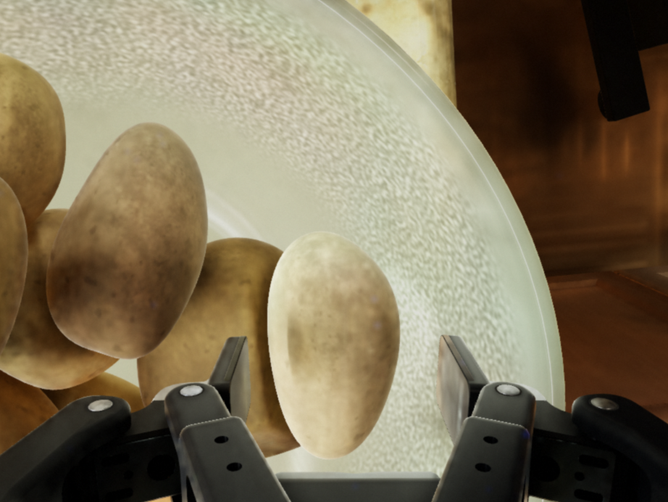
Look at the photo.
Q1. Depth reading at the potato near (309,338), in centimetres?
A1. Around 18.2 centimetres

Q2. How far does the potato near (309,338) sit from the point at (163,383), in centimetres?
A2. Around 7.1 centimetres

Q3. I'd like the distance from the camera to the point at (145,489). Report lengths in centimetres.
A3. Around 12.0 centimetres

